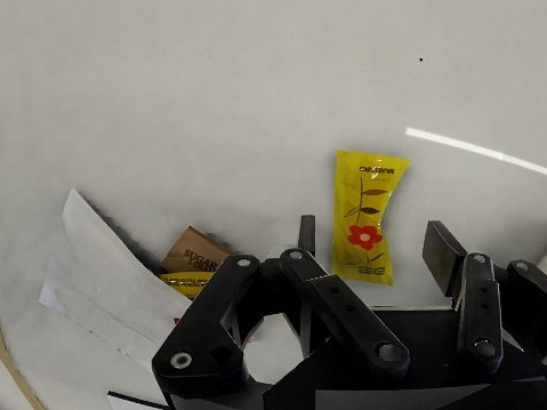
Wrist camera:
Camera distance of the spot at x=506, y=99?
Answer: approximately 14.8cm
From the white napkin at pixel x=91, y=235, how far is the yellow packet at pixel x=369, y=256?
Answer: approximately 17.2cm
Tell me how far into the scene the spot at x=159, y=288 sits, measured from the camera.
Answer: approximately 18.8cm
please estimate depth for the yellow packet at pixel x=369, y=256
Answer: approximately 17.8cm
